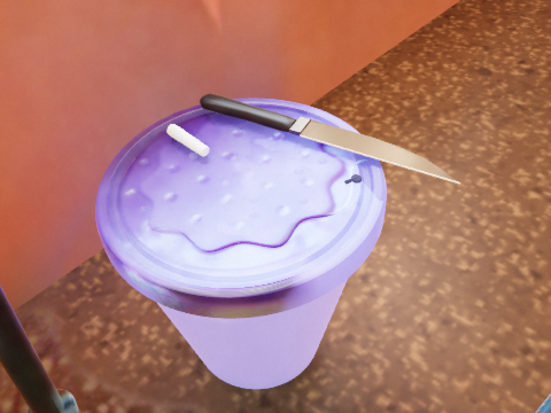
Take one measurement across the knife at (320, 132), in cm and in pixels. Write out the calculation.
True span ≈ 21.3 cm
Opposite edges: (201, 97), (440, 168)
Apparent span = √((440 - 201)² + (168 - 97)²) = 249 px
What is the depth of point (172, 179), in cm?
50.3
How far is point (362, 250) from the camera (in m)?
0.435
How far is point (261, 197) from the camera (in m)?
0.476
